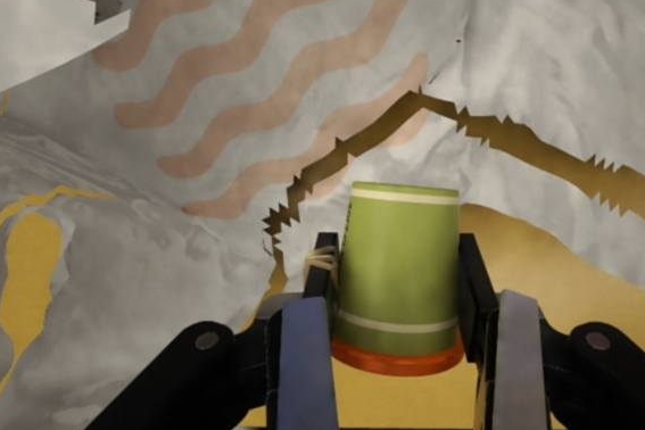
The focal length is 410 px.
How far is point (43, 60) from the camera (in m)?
0.098
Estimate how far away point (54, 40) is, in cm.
9.6
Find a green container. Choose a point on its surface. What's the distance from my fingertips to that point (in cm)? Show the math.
Where the fingertips would meet: pixel (395, 253), depth ≈ 14.6 cm
Green container: pixel (412, 282), depth ≈ 11.9 cm
Forward = object depth - fingertip depth = 11.9 - 14.6 = -2.7 cm
Right of the fingertips ≈ 0.4 cm
Down from the fingertips ≈ 0.5 cm
Straight-line distance = sqrt(forward^2 + right^2 + down^2) = sqrt((-2.7)^2 + 0.4^2 + 0.5^2) = 2.8 cm
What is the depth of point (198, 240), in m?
0.285
